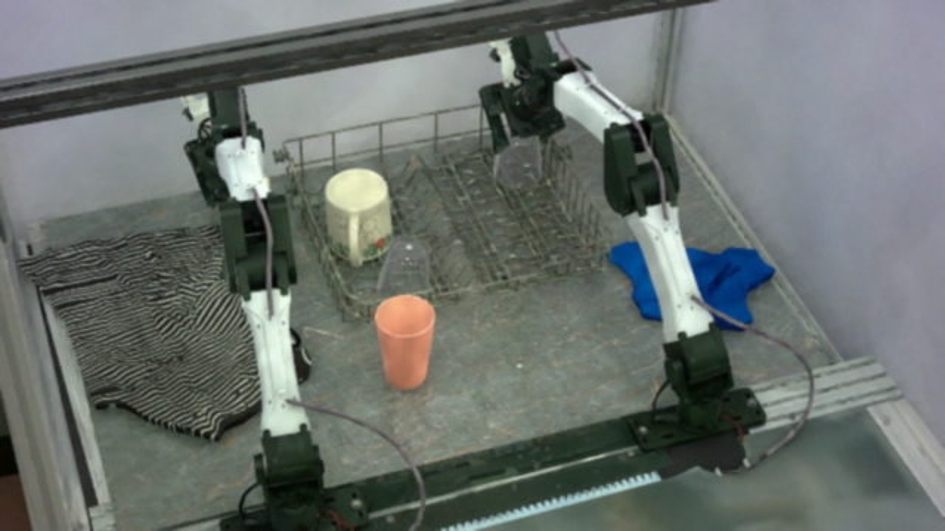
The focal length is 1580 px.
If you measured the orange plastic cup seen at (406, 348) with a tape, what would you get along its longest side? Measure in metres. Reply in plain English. I'd guess 0.14 m.
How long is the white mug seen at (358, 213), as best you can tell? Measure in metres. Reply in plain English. Somewhere around 0.15 m.
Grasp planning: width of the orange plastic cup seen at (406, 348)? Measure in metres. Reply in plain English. I'd estimate 0.08 m.
